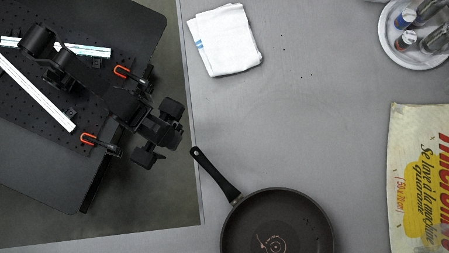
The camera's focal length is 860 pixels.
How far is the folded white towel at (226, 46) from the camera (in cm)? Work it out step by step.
True size ≈ 19.0 cm
Edge pixels: (213, 10), (236, 72)
Size in the image = sqrt((236 - 213)^2 + (72 - 10)^2) = 66 px
Depth = focal length * true size / size in the image = 860 * 19.0 / 66 = 247.6 cm
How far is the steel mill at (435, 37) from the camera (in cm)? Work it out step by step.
True size ≈ 4.9 cm
Edge pixels: (431, 32), (442, 46)
Size in the image = sqrt((442 - 431)^2 + (46 - 32)^2) = 18 px
Depth = focal length * true size / size in the image = 860 * 4.9 / 18 = 234.1 cm
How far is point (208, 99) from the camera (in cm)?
240.6
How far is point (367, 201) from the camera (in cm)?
239.8
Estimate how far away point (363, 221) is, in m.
2.390
